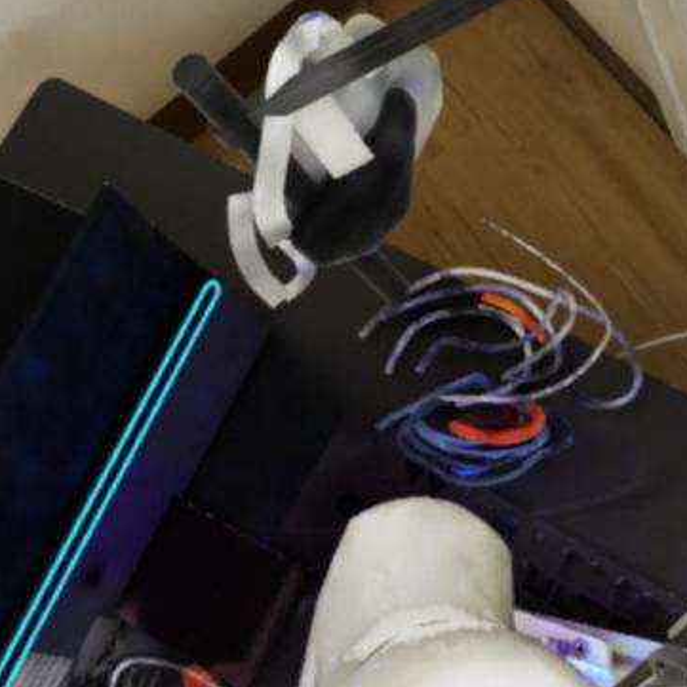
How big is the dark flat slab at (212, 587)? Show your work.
True span ≈ 11.7 cm
Edge pixels: (177, 652), (243, 532)
Apparent span = √((243 − 177)² + (652 − 532)²) = 137 px
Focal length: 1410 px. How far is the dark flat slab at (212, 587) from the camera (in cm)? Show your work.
Depth = focal length × true span ÷ apparent span = 1410 × 11.7 ÷ 137 = 120.4 cm
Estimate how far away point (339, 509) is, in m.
1.231
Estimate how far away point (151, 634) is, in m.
1.239
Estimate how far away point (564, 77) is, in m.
2.132
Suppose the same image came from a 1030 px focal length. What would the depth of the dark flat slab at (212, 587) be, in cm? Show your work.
Depth = focal length × true span ÷ apparent span = 1030 × 11.7 ÷ 137 = 88.0 cm
